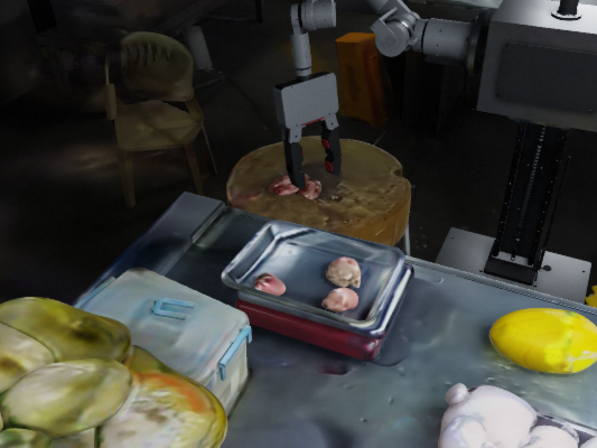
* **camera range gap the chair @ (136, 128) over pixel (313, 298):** 6.0 ft.
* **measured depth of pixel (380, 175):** 6.7 ft.
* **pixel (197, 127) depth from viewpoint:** 10.5 ft.
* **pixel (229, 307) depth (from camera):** 4.2 ft.
